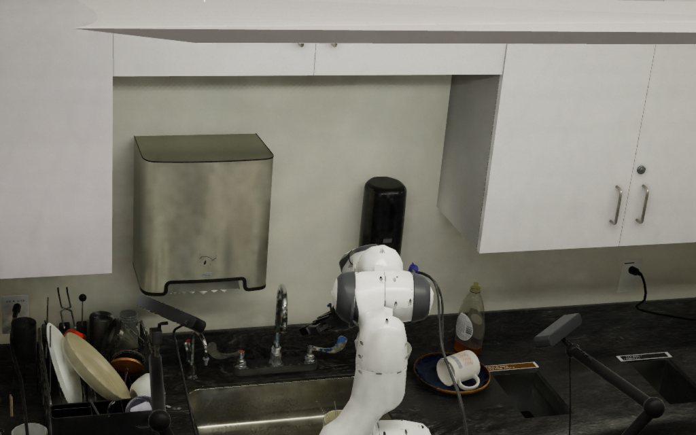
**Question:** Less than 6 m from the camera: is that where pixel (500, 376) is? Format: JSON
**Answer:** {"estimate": true}

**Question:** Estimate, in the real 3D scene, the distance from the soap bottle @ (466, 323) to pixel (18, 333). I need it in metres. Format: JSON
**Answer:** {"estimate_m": 1.29}

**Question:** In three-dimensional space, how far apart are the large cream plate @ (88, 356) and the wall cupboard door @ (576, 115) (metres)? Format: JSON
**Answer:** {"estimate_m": 1.39}

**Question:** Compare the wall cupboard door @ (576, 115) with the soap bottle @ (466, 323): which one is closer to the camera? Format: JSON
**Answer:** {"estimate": "wall cupboard door"}

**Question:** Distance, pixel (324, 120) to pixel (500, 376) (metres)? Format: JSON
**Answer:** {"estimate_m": 0.94}

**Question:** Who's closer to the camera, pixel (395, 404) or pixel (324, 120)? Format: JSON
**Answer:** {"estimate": "pixel (395, 404)"}

